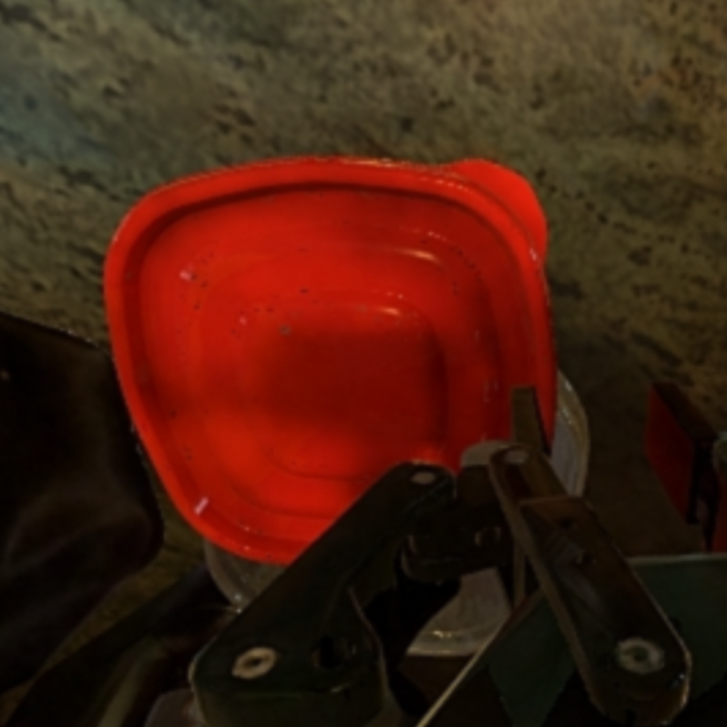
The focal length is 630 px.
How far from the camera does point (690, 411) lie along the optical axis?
0.437ft

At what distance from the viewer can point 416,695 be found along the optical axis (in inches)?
15.85

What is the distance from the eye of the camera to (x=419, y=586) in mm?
121

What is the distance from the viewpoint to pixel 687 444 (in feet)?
0.407

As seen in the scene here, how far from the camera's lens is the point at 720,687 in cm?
6.3
